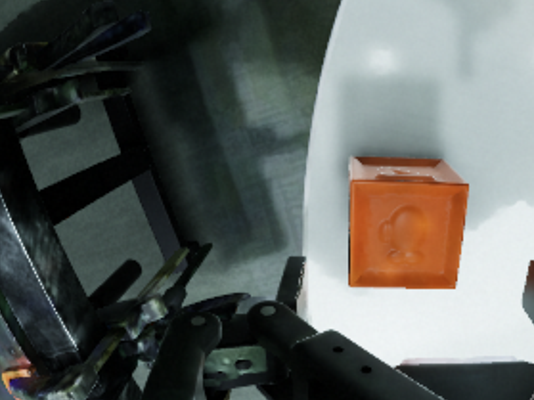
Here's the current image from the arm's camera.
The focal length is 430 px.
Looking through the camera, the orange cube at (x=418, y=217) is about 194 mm away.
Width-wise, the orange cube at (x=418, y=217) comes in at 54 mm.
